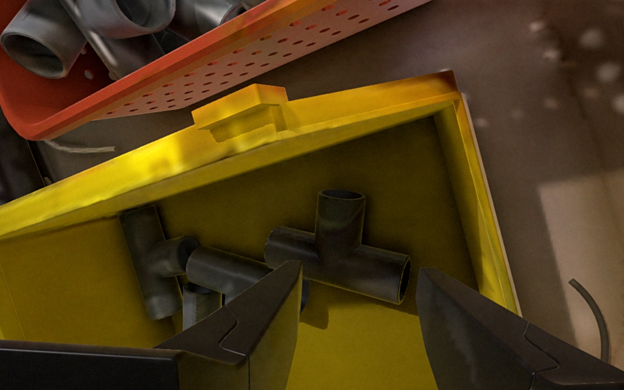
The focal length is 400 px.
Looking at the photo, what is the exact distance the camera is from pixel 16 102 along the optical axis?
0.163 meters

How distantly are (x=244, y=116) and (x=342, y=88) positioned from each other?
0.092 metres

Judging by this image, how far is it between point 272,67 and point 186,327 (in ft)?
0.482

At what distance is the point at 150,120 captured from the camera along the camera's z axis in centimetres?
23.7

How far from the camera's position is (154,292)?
0.755 ft

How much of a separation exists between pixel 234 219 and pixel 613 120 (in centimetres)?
17.2

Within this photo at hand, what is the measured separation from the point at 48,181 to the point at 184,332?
0.928 ft

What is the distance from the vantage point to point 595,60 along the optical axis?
139 millimetres

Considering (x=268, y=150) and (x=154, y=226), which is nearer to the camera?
(x=268, y=150)

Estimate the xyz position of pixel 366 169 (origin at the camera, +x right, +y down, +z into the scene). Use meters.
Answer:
(0.025, -0.011, 0.180)

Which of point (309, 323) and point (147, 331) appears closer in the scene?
point (309, 323)

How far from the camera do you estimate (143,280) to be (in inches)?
9.06

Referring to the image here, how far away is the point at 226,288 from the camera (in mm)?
203

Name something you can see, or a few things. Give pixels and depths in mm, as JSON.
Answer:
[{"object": "tee", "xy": [334, 232], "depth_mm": 170}, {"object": "cable", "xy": [58, 147], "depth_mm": 275}]

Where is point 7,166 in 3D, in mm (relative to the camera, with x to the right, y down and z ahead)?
(-203, -19, 265)

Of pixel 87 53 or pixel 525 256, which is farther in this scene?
pixel 87 53

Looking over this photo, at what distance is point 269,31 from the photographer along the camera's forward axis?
0.110 metres

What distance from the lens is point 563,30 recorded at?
0.141 m
